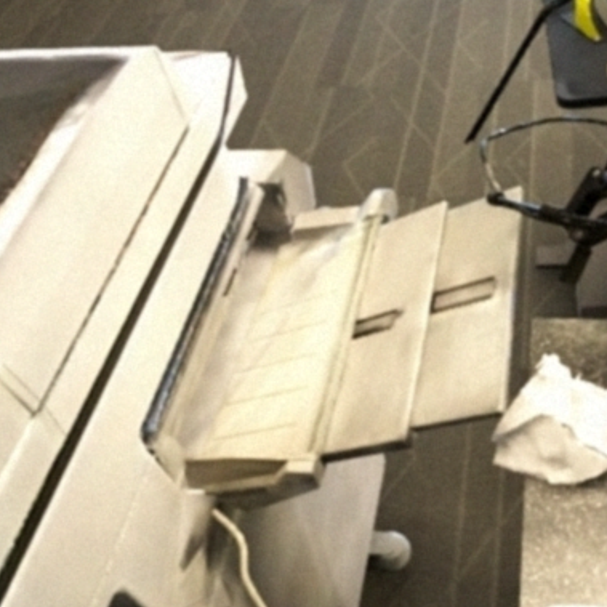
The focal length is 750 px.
If I'm looking through this camera, how far away is the white crumpled tissue at x=542, y=444? Use a full sentence.
Along the camera's viewing axis, the white crumpled tissue at x=542, y=444 is 630 mm out.
Out of point x=476, y=373 and point x=226, y=325, which is closer in? Use a full sentence.
Between point x=476, y=373 and point x=226, y=325, the one closer to the camera is point x=476, y=373.
For the log: distance between point x=476, y=373 and the white crumpled tissue at x=542, y=444? Use a full sentence.
The direct distance between point x=476, y=373 and the white crumpled tissue at x=542, y=444 works out to 84 mm.
State how much farther from the camera point x=505, y=518 is than point x=306, y=188. Use a full sentence.
The distance from the camera to point x=505, y=518 minus the distance to point x=306, y=188 comes out to 470 mm.
How far from the camera would you say point x=66, y=114 is? Use a full sentence.
Point x=66, y=114 is at a depth of 609 mm.
What's the depth to point x=293, y=351? Use a full sentence.
Along the camera's viewing axis, point x=293, y=351 is 849 mm out.
